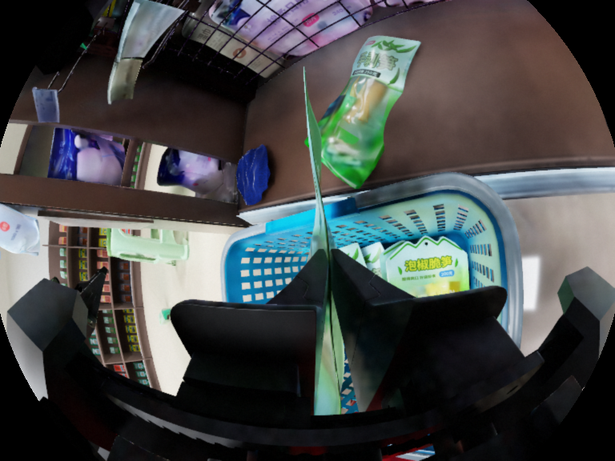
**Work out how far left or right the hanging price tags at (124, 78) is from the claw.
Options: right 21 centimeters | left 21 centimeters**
left 21 centimeters

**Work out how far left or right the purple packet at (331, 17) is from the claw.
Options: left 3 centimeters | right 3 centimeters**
right 3 centimeters

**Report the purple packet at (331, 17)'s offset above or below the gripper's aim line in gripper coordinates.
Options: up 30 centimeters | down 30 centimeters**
up 30 centimeters

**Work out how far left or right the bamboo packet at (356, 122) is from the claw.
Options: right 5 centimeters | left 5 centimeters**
right 5 centimeters

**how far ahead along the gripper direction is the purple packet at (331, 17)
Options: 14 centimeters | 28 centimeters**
28 centimeters

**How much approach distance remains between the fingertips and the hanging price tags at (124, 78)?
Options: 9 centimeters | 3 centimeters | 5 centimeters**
9 centimeters

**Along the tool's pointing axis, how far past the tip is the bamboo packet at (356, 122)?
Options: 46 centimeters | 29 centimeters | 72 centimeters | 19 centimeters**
19 centimeters

